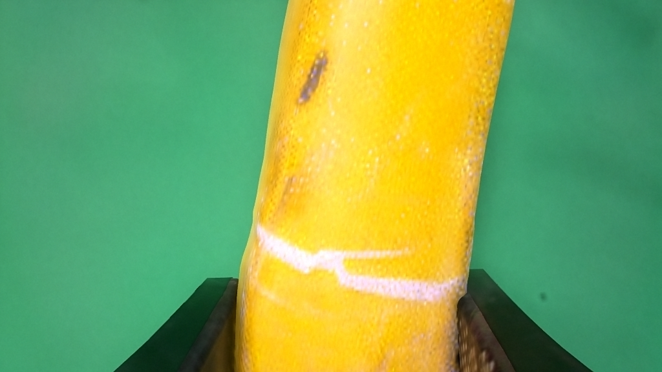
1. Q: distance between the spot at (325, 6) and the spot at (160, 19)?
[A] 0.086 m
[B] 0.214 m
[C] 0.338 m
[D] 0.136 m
[A]
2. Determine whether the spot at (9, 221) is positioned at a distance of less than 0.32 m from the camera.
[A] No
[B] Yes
[B]
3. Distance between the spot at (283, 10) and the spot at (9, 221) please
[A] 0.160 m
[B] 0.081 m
[B]
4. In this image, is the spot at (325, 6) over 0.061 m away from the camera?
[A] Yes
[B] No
[A]
